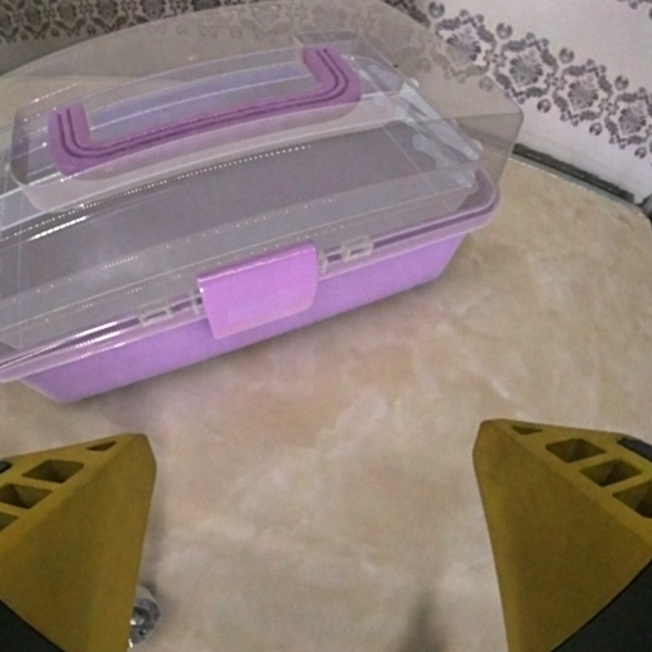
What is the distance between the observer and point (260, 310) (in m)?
0.162

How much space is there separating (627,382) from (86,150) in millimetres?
335

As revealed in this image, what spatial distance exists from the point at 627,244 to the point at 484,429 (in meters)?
0.321

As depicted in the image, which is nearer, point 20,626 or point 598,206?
point 20,626

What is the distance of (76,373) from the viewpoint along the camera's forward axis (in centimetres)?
16.3

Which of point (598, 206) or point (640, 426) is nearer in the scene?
point (640, 426)

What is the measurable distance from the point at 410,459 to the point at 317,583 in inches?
3.08

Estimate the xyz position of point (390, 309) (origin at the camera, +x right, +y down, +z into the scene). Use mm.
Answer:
(38, -9, 239)

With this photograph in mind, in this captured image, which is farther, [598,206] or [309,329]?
[598,206]

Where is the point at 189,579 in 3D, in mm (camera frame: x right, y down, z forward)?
(-62, 124, 164)

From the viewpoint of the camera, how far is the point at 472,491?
0.647ft

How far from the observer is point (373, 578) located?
0.571 feet

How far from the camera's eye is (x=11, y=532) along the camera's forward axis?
0.042 meters

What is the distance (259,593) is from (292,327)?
0.456ft

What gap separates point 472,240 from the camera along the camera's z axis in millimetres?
270

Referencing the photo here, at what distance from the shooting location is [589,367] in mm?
236

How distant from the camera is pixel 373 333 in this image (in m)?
0.231
